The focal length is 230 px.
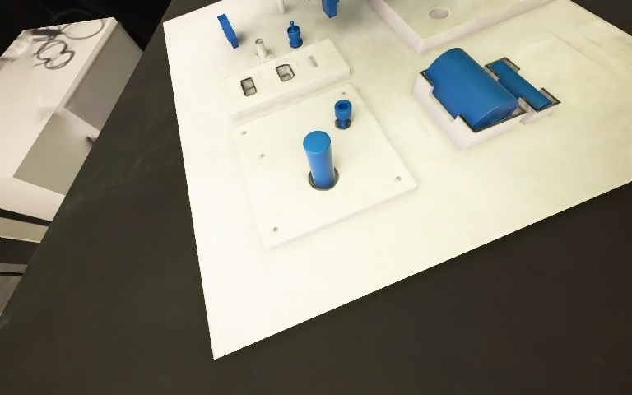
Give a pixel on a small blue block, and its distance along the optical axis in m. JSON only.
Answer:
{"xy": [230, 34], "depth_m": 0.237}

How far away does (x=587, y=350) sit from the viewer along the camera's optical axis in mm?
119

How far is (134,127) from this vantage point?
23.1cm

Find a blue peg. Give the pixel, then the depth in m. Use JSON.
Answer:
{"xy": [322, 168], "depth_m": 0.137}

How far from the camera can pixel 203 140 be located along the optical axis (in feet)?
0.666

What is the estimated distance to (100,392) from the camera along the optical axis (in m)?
0.141

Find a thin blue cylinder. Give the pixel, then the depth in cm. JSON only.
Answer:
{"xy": [508, 74], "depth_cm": 17.0}

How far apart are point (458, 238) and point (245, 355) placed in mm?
150

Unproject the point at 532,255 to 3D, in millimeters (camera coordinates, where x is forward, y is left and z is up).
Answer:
(139, -133, -36)

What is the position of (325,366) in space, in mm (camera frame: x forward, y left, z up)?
(131, -5, -98)

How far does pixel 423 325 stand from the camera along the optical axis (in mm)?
132

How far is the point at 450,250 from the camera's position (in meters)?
0.140

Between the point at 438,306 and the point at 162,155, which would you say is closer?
the point at 438,306

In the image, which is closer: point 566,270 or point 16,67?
point 566,270

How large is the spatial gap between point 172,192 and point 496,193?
0.808ft

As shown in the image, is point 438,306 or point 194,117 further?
point 194,117

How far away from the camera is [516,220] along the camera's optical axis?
14.2cm

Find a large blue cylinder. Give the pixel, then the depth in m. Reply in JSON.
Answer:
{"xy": [464, 76], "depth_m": 0.152}

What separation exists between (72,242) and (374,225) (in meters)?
0.243

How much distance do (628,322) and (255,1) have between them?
0.427 meters

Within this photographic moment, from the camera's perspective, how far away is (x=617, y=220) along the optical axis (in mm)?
140

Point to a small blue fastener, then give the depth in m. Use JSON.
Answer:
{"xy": [340, 109], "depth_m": 0.167}
